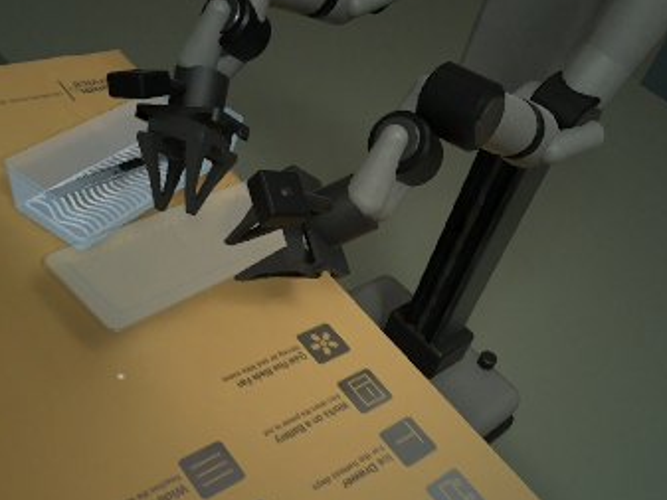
Input: What depth does the camera see the spot at x=224, y=334 at, in metres?
Output: ~0.766 metres.
Input: What depth does the camera see the spot at x=297, y=352 at, in metres?
Output: ~0.772 metres.
Input: What depth does the camera see the spot at x=208, y=453 at, in metres?
Output: ~0.659 metres.
Input: What depth does the camera see the spot at x=185, y=441 at, in metres?
Output: ~0.662 metres.
Input: What depth does the camera see the spot at x=297, y=232 at, in metres?
Output: ~0.667 metres.
Input: What depth does the camera see the spot at x=194, y=161 at, in metres?
Output: ~0.733 metres.
Input: What's the depth of the spot at x=499, y=161 in this frame, in metres?
Output: ~1.294 metres.
Input: Based on this photo, what's the distance between the spot at x=297, y=232 and the spot at x=224, y=334, in metres?
Output: ~0.165 metres.
